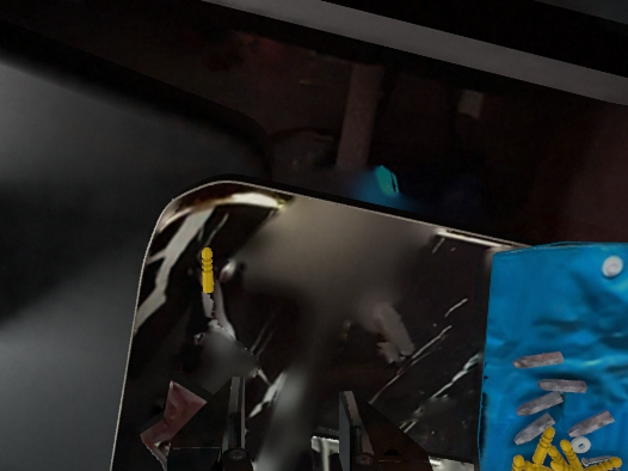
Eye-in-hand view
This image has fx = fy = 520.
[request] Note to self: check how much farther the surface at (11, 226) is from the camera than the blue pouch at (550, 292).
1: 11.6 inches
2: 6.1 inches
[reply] 1: 11.6 inches
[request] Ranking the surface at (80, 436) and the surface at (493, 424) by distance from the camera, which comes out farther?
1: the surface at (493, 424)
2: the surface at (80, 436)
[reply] 2: the surface at (80, 436)
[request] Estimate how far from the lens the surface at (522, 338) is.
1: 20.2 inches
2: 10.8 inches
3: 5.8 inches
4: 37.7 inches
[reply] 2: 10.8 inches
